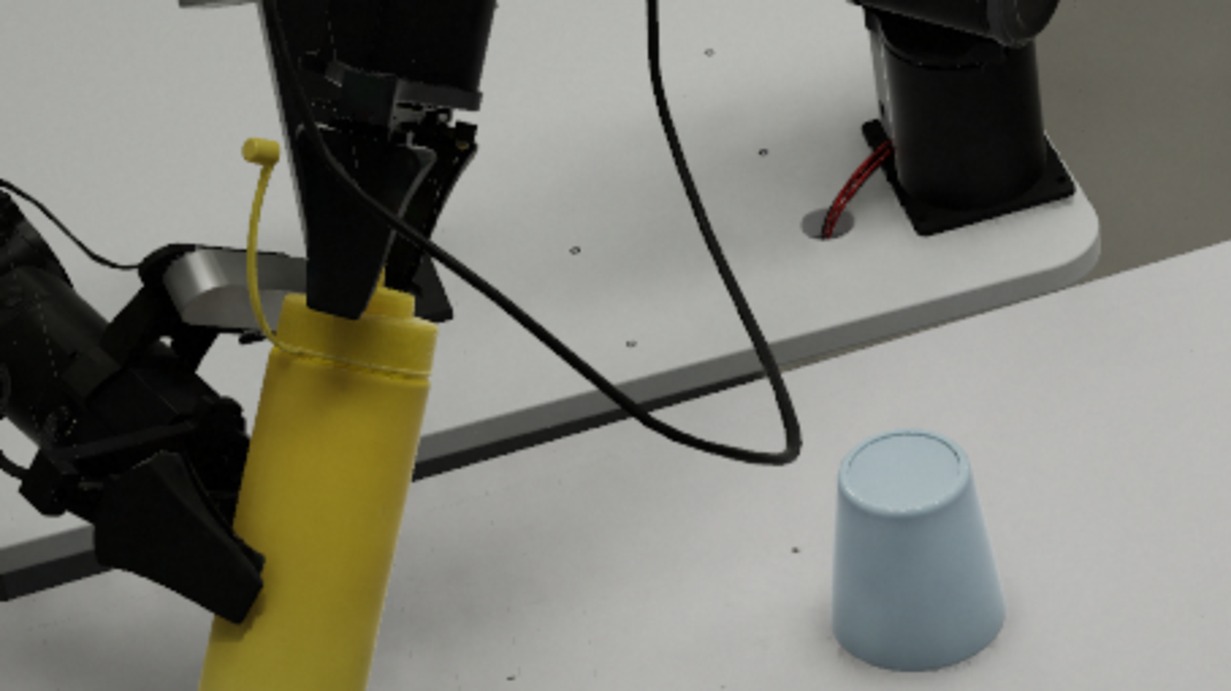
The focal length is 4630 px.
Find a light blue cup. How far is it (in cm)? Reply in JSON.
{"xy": [909, 583], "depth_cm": 192.5}
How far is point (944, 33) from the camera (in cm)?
213.6
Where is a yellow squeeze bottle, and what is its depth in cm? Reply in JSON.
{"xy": [318, 421], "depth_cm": 176.0}
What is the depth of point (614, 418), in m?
2.330
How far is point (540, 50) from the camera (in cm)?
233.0
